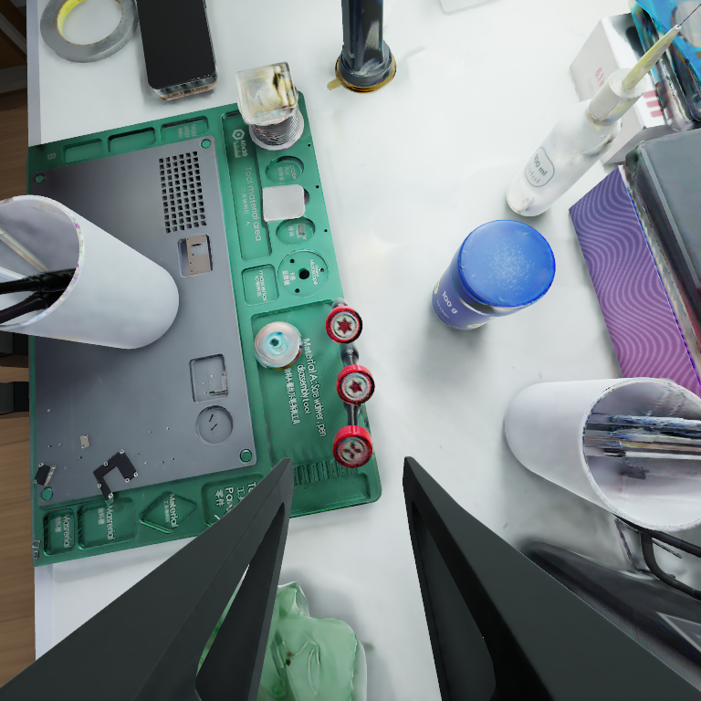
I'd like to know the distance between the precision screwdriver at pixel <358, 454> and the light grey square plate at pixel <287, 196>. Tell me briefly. Close to 9.5 inches.
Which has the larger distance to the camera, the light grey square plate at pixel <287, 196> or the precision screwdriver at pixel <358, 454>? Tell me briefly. That's the light grey square plate.
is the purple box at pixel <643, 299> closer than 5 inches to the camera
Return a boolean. false
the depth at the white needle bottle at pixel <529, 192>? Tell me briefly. 9.4 inches, roughly.
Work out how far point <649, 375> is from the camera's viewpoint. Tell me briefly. The depth is 8.6 inches.
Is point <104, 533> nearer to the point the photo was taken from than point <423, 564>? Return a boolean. false
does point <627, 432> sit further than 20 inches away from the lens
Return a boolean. false
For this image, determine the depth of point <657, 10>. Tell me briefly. 8.8 inches or so.
